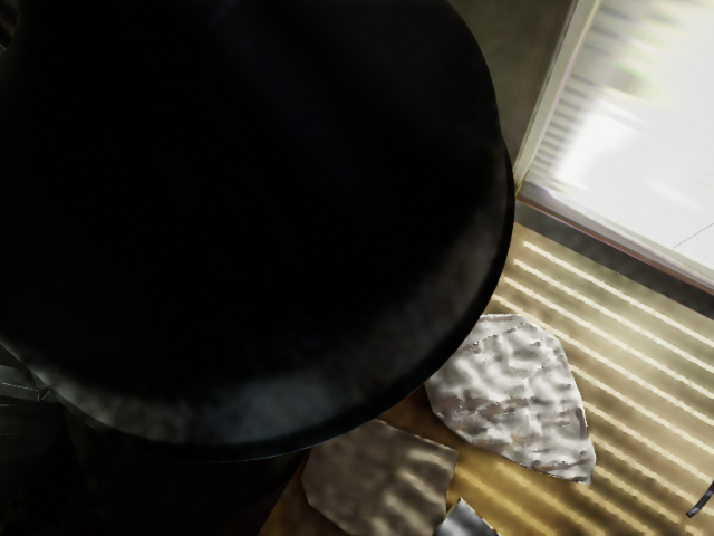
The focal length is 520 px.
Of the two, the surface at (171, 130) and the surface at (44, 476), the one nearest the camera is the surface at (171, 130).
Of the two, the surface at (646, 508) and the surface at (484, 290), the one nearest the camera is the surface at (484, 290).
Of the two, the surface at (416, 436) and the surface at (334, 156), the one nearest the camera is the surface at (334, 156).
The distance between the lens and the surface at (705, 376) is 0.614 m.
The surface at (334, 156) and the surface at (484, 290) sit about 0.079 m from each other.
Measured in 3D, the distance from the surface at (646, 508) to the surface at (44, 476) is 1.423 m.
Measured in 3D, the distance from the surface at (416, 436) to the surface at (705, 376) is 0.349 m.
